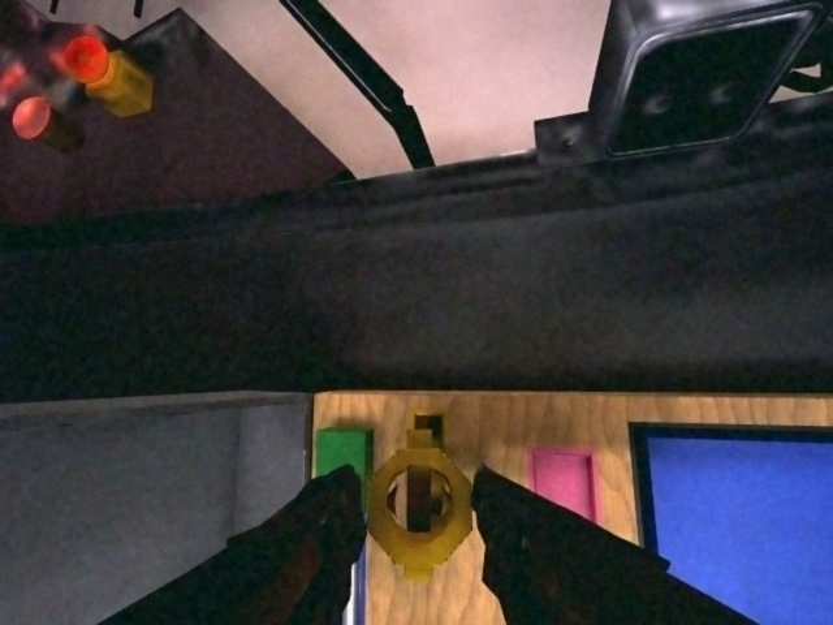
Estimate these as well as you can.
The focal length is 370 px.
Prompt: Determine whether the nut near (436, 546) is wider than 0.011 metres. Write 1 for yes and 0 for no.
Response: 1

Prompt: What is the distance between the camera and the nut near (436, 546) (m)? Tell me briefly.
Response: Close to 0.09 metres.

